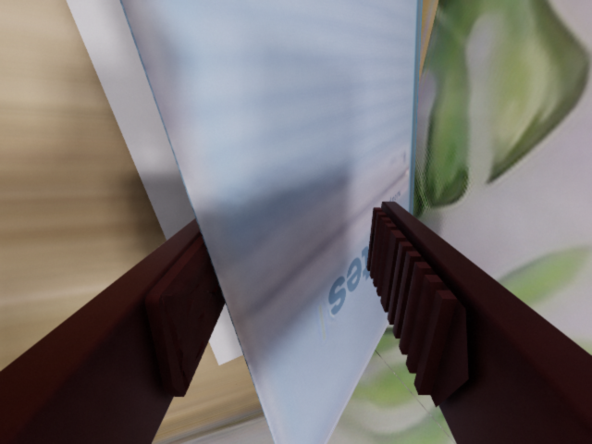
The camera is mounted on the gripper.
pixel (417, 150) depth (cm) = 20
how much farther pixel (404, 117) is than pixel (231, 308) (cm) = 7
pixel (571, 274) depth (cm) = 13
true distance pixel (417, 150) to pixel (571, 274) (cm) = 11
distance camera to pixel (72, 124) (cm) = 10
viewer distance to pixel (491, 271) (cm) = 17
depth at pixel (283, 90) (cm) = 6
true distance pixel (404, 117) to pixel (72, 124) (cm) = 15
